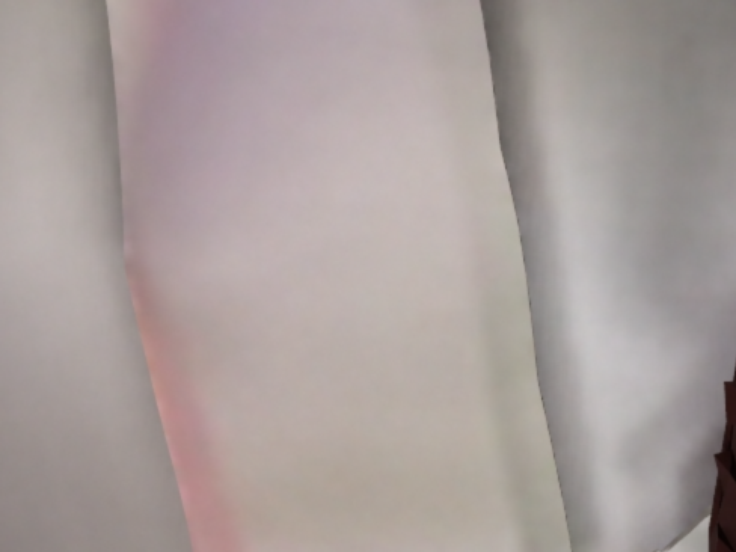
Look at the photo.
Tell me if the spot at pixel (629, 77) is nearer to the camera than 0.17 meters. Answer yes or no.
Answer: yes
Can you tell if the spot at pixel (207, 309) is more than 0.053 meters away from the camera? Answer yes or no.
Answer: yes
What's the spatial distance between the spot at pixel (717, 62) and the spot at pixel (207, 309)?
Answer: about 0.045 meters
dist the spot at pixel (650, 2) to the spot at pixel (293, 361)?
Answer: about 0.040 meters
